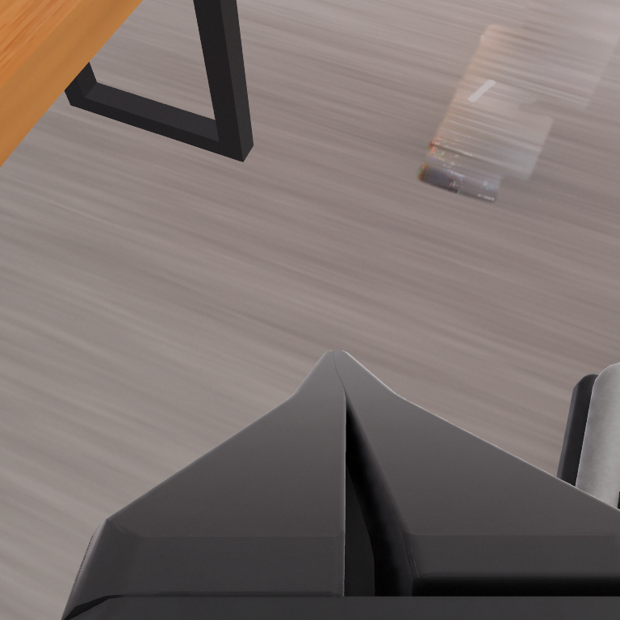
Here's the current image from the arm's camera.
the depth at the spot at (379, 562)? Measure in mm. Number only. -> 62
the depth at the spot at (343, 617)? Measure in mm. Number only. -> 42
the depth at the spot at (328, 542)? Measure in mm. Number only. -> 47
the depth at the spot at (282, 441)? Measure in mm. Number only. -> 69
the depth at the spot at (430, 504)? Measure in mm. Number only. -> 53
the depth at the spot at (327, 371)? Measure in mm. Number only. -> 102
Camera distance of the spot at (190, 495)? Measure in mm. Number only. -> 55
